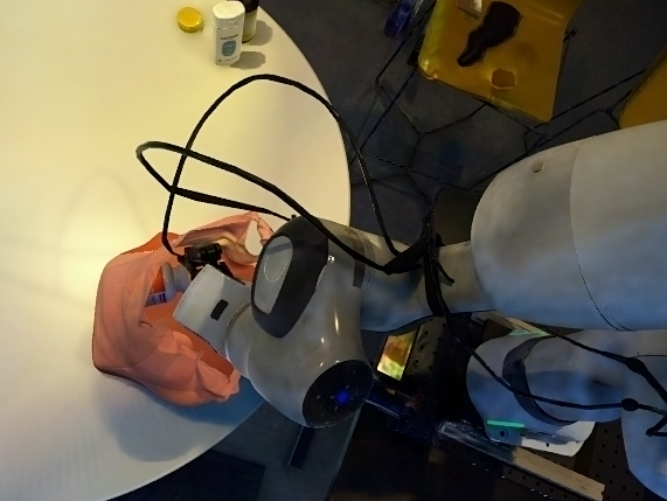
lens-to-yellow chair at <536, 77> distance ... 148 cm
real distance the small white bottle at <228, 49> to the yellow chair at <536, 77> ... 101 cm
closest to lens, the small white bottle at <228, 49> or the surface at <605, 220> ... the surface at <605, 220>
